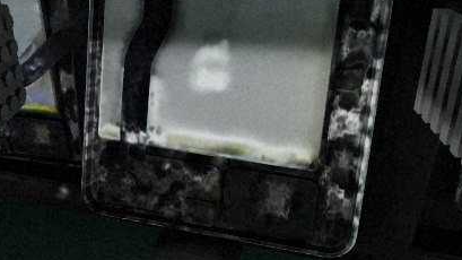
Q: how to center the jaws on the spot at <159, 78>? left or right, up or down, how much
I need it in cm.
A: left by 1.6, down by 1.3
